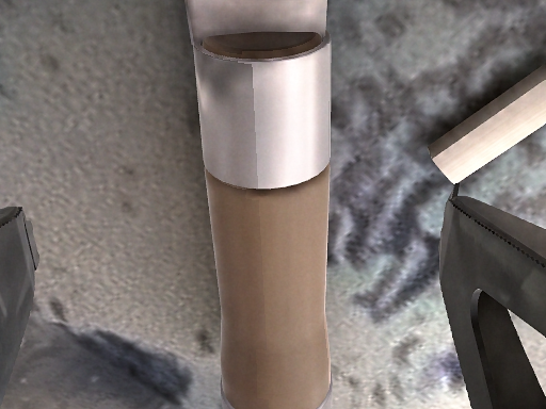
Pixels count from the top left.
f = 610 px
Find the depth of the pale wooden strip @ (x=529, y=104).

6.2 inches from the camera.

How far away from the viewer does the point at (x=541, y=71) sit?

Estimated at 6.2 inches.

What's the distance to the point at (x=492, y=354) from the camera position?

Maybe 3.7 inches.

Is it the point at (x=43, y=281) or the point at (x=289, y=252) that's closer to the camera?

That would be the point at (x=289, y=252).

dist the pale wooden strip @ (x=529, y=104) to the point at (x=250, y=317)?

Somewhere around 3.7 inches.

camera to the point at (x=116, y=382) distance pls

That's 9.1 inches.

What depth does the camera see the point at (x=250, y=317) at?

It's 6.6 inches away.

